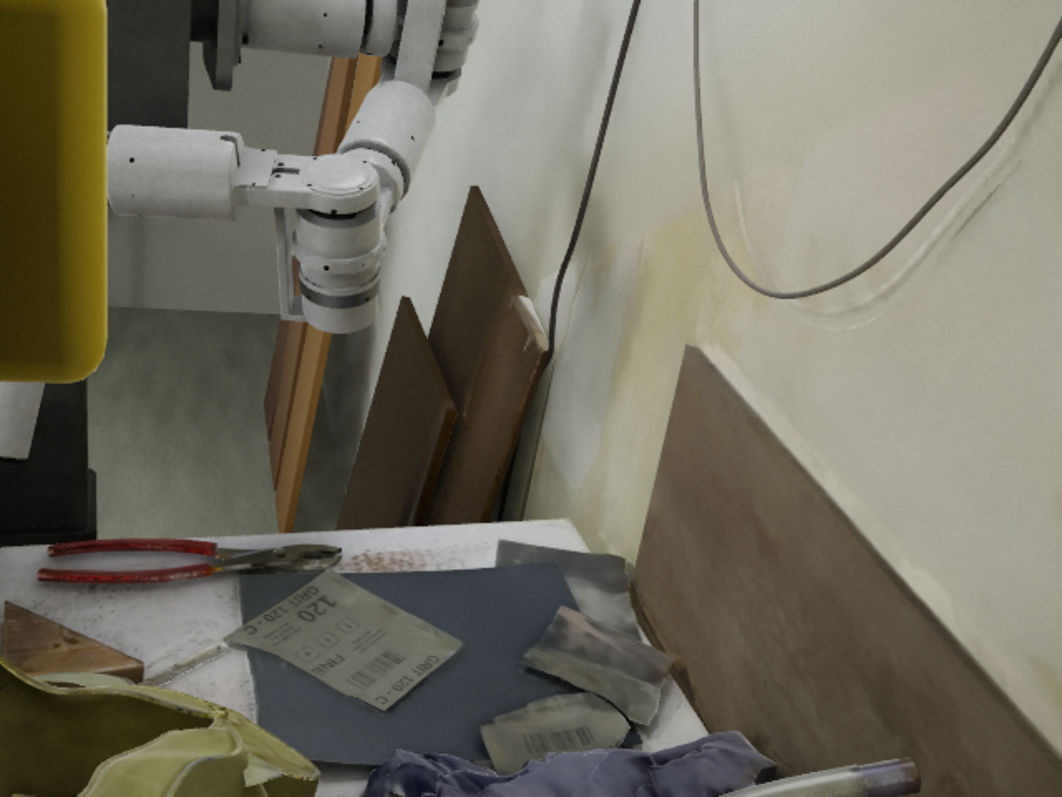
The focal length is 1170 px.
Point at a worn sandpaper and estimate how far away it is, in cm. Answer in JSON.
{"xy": [623, 673], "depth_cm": 96.3}
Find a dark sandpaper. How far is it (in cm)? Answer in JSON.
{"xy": [588, 575], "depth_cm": 111.2}
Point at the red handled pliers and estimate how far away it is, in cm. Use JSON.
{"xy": [249, 560], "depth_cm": 103.6}
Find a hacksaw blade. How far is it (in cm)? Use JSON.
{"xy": [206, 653], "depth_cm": 92.8}
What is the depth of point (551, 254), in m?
1.418
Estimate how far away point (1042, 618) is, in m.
0.608
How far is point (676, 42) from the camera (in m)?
1.078
